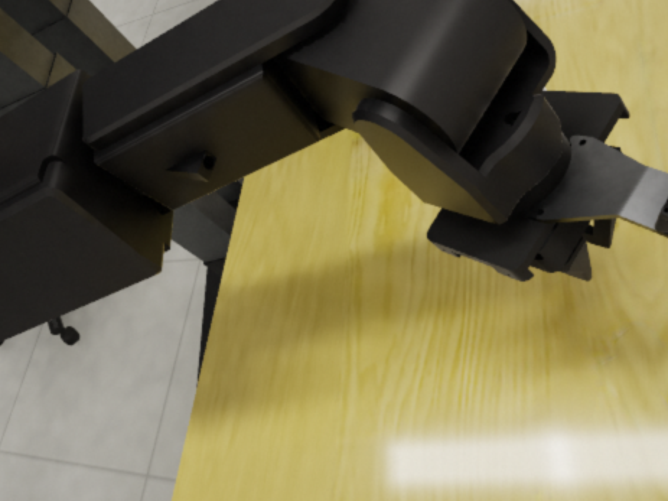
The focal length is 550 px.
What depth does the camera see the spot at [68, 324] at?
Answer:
About 1735 millimetres from the camera.
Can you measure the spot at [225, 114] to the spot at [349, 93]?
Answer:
The distance is about 62 millimetres.
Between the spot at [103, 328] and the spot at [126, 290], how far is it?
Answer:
Approximately 131 millimetres.
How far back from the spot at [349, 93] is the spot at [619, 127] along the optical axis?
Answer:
That's about 219 millimetres.
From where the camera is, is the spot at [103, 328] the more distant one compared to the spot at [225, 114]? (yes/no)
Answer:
Yes.
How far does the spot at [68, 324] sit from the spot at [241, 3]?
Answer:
1725 millimetres or so.
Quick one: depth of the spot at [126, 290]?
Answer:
1690 millimetres or so.
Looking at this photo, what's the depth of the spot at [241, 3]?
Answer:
The camera is 252 millimetres from the spot at [241, 3].
